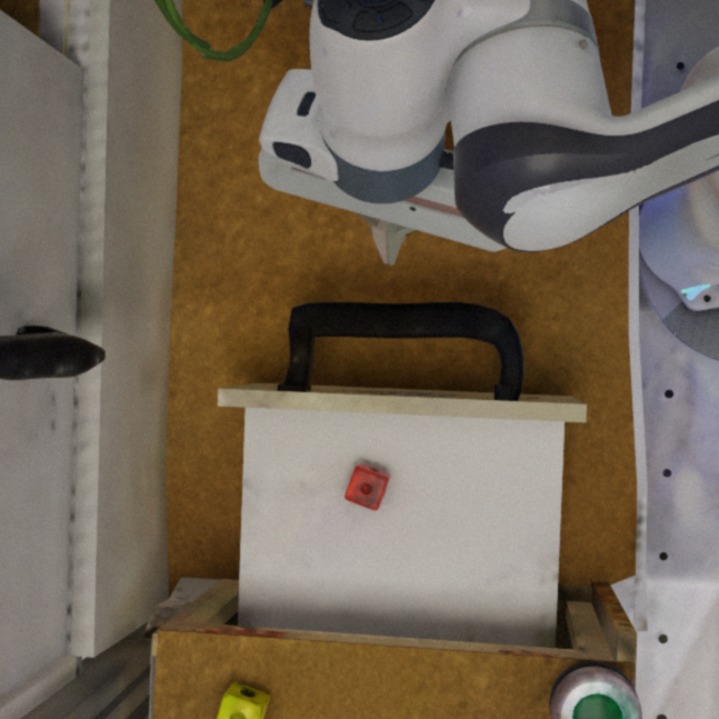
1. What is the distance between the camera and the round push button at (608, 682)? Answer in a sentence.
It's about 81.7cm away.
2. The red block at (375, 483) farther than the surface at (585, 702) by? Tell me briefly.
Something like 13.8cm.
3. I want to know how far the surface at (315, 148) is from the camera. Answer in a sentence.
Its depth is about 72.2cm.
